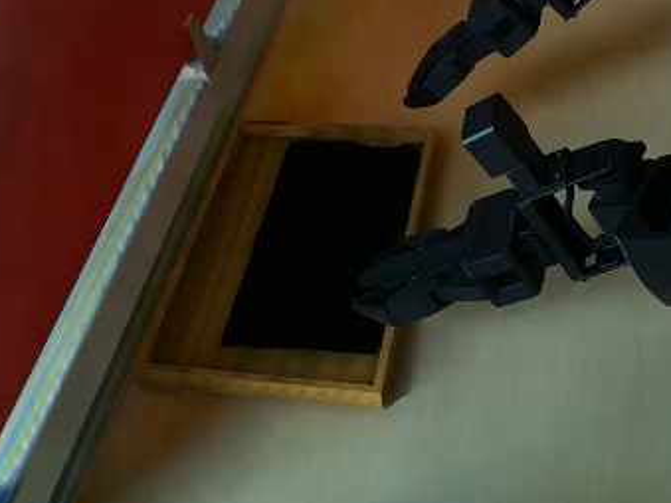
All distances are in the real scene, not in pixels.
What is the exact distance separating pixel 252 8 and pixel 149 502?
751 mm

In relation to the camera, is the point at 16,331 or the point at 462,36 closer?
the point at 16,331

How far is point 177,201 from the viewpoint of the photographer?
3.860 ft

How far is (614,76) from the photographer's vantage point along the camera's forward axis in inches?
51.44

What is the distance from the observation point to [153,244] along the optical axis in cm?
112.2

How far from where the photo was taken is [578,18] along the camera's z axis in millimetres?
1403

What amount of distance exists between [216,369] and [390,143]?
374mm

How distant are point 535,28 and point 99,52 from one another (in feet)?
1.41

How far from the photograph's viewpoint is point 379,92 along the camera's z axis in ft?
4.37

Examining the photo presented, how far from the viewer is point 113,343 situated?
40.53 inches

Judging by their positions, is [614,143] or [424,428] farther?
[424,428]

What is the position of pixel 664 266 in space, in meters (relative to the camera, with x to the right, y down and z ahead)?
(0.226, 0.010, 0.739)

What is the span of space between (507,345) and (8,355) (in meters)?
0.46

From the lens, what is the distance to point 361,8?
58.03 inches

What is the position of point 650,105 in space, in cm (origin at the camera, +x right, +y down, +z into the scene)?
(36.8, -17.1, 125.9)

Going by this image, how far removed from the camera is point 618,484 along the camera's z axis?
2.955 feet

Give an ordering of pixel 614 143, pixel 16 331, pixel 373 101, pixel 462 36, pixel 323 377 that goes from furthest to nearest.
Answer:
1. pixel 373 101
2. pixel 462 36
3. pixel 323 377
4. pixel 16 331
5. pixel 614 143

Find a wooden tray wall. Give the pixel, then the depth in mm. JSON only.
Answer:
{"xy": [204, 379], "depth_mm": 998}
